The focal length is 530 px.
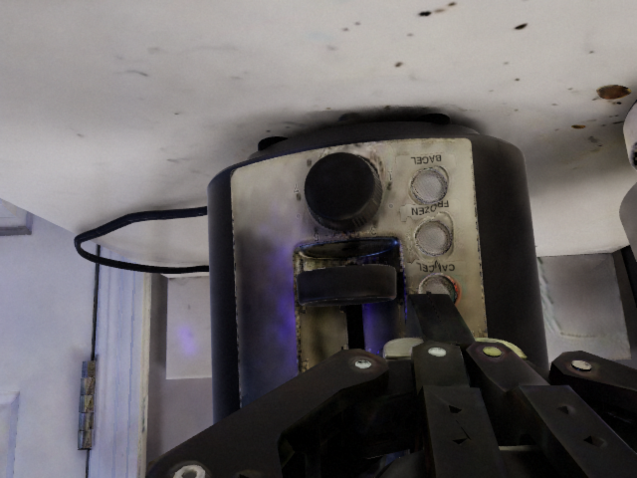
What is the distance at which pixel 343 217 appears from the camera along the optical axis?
191mm

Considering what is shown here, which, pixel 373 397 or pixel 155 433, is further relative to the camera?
pixel 155 433

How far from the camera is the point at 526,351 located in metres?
0.198

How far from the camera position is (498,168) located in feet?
0.689

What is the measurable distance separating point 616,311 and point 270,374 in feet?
1.578

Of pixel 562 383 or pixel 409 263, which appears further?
pixel 409 263

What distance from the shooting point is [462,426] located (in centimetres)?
9.0

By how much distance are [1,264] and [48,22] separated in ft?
1.827

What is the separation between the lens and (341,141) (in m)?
0.208

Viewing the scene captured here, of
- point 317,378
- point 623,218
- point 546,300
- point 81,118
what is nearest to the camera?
point 317,378

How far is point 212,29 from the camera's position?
0.167m

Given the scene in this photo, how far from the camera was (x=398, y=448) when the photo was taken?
121 millimetres

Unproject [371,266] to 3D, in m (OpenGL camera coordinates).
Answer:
(0.018, -0.009, -0.181)

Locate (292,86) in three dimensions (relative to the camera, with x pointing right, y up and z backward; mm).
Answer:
(-10, 58, -203)

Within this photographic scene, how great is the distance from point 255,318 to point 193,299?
15.53 inches

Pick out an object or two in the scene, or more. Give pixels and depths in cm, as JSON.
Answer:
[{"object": "toaster power cord", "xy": [135, 267], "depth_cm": 46.8}]

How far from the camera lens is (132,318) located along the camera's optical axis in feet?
1.936

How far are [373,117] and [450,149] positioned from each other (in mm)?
42
